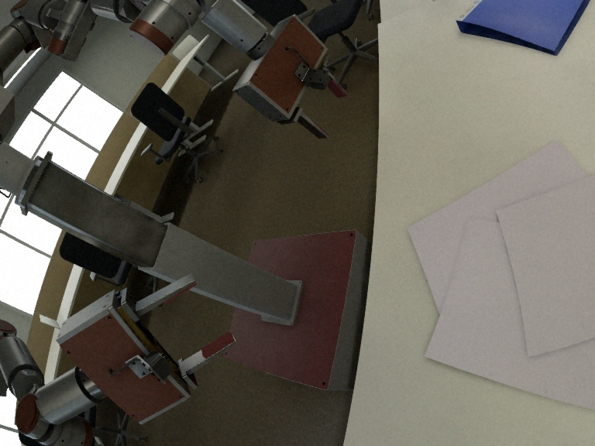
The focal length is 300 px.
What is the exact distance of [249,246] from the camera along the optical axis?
200.3 centimetres

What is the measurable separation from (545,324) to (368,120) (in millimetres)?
1712

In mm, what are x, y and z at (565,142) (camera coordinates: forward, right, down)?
(333, 418, -126)

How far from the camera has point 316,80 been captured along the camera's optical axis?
1.336 ft

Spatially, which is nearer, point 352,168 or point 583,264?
point 583,264

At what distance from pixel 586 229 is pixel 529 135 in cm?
18.8

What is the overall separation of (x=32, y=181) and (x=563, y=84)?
1100 mm

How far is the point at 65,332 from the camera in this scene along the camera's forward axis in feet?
0.774

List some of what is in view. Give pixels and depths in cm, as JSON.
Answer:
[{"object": "pale lavender sheet", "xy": [486, 313], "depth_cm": 33.0}]

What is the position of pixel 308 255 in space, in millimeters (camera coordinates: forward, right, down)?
(1198, 44, 127)

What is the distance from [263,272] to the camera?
3.364ft

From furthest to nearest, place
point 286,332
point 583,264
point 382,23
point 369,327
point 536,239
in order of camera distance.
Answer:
1. point 286,332
2. point 382,23
3. point 369,327
4. point 536,239
5. point 583,264

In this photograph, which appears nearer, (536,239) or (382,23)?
(536,239)

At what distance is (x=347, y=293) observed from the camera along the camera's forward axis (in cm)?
100.9

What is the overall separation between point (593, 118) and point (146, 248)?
39.50 inches

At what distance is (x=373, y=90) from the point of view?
6.216 feet

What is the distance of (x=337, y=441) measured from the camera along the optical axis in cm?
103.4

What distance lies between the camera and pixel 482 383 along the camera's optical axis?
0.295 metres
